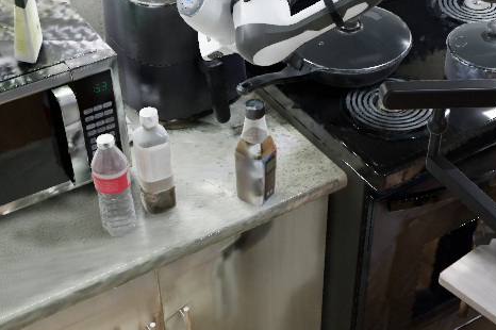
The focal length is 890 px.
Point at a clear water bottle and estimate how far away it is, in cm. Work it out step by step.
Location: (114, 182)
Opposite edges: (98, 194), (129, 188)
Size in pixels = √((129 - 98)² + (194 - 188)²) = 32 px
Real size ≈ 5.7 cm
Depth = focal length · real size / size in pixels = 890 · 5.7 / 32 = 158.5 cm
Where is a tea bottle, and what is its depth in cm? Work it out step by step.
Location: (254, 167)
Opposite edges: (234, 161), (276, 161)
Size in pixels = 276 - 234 = 42 px
Real size ≈ 7.9 cm
Depth = focal length · real size / size in pixels = 890 · 7.9 / 42 = 167.4 cm
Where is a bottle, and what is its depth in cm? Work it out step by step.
Location: (155, 150)
Opposite edges: (137, 172), (173, 166)
Size in pixels = √((173 - 137)² + (172 - 166)²) = 36 px
Real size ≈ 6.6 cm
Depth = focal length · real size / size in pixels = 890 · 6.6 / 36 = 163.2 cm
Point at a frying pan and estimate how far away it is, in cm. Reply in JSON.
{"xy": [251, 86], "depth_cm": 171.9}
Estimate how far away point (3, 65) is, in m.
1.554
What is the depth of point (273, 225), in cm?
179.6
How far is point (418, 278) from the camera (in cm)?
197.4
